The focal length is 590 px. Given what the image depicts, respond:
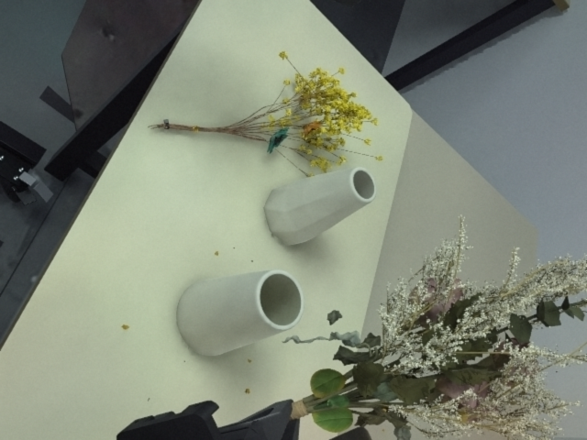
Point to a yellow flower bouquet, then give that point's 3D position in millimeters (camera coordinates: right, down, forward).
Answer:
(273, 142), at (-24, -93, 707)

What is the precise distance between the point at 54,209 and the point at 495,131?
112.1 centimetres

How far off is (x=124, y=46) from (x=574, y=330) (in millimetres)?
1279

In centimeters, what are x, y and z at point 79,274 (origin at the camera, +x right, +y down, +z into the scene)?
(-20.2, 5.2, 55.5)

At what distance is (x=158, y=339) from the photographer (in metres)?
0.588

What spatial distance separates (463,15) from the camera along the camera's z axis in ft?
6.768

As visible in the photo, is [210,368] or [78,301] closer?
[78,301]

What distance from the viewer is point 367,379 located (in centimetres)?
34.8

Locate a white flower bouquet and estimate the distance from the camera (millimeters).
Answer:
[451, 390], 361 millimeters

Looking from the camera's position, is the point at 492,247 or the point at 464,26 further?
the point at 464,26

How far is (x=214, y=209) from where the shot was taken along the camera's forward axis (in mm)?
671

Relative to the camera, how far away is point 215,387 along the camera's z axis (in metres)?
0.615

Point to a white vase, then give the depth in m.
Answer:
[280,303], 0.582 m

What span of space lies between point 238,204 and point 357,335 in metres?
0.368

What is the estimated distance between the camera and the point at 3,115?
1.333 m

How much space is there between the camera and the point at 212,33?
29.05 inches

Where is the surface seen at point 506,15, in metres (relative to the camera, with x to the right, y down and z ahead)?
(0.614, -0.590, 1.690)

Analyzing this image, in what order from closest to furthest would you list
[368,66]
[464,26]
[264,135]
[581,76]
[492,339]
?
[492,339], [264,135], [368,66], [581,76], [464,26]

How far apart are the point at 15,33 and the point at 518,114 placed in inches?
49.71

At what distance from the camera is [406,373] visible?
34.2 centimetres
